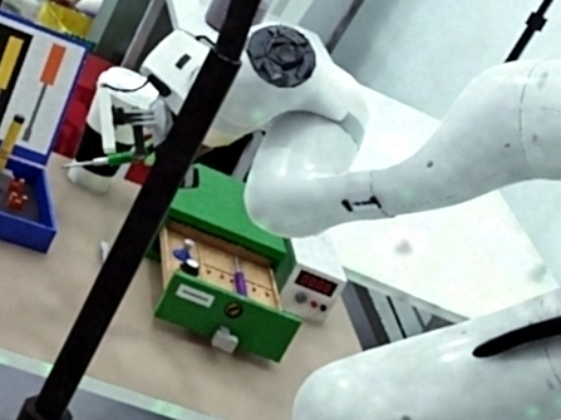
Please tell me the depth of the spot at 201,221 as seen from the camera.
Answer:
~1.8m
Work out which of the spot at 266,390 and the spot at 133,256 is closer to the camera.
Answer:
the spot at 133,256
Would you say the spot at 250,25 or the spot at 106,383 is farther from the camera?
Answer:
the spot at 106,383
How much distance separates the camera from the spot at 168,330?
Answer:
~1.6m
dist the spot at 133,256 to the spot at 106,383?
Answer:
~0.7m
Depth of the spot at 483,225 from the viewer?
Answer:
~2.7m
I want to know how far the spot at 266,390 is from the spot at 250,25.
Answer:
~0.9m
